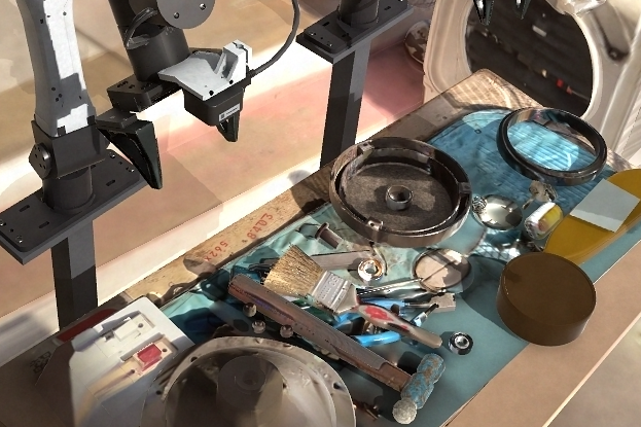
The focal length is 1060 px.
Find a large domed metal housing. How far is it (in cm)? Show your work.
Position in the image: (265, 398)
Edges: (141, 422), (355, 422)
Span in the image = 355 - 141 = 214 px
Physical span ~ 22.6 cm
Distance from the camera = focal length * physical span / span in the image = 1060 * 22.6 / 214 = 111.9 cm
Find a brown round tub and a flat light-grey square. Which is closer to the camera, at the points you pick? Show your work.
Brown round tub: at (528, 299), depth ~ 127.9 cm
Flat light-grey square: at (601, 201), depth ~ 142.5 cm
Depths: 127.9 < 142.5
Answer: brown round tub
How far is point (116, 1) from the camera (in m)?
0.967
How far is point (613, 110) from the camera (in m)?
2.188
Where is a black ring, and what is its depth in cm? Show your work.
Position in the image: (524, 164)
Edges: (497, 131), (606, 161)
Span in the image = sqrt((606 - 497)**2 + (161 - 131)**2) = 113 px
Physical span ~ 16.0 cm
Distance from the camera = focal length * physical span / span in the image = 1060 * 16.0 / 113 = 150.1 cm
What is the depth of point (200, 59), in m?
0.980
